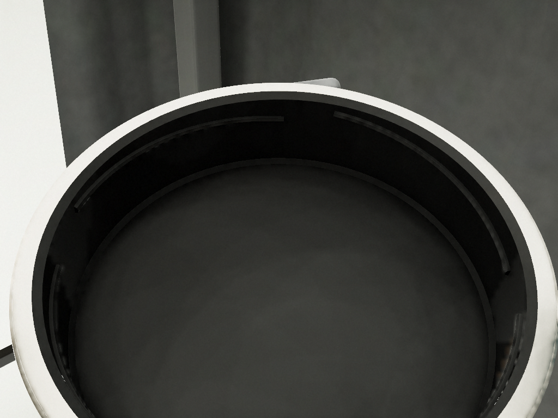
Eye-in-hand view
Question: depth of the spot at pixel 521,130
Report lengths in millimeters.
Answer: Relative to the camera, the spot at pixel 521,130 sits at a depth of 962 millimeters.

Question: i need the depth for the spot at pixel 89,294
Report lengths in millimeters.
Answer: The spot at pixel 89,294 appears at a camera distance of 99 millimeters.

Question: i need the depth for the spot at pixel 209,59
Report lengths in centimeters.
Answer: The camera sees the spot at pixel 209,59 at a depth of 133.1 centimeters.

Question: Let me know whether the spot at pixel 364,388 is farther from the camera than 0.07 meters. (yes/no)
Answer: yes

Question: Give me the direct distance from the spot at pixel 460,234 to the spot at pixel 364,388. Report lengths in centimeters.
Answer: The direct distance between the spot at pixel 460,234 and the spot at pixel 364,388 works out to 3.2 centimeters.

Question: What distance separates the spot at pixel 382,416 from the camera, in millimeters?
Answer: The distance between the lens and the spot at pixel 382,416 is 87 millimeters.

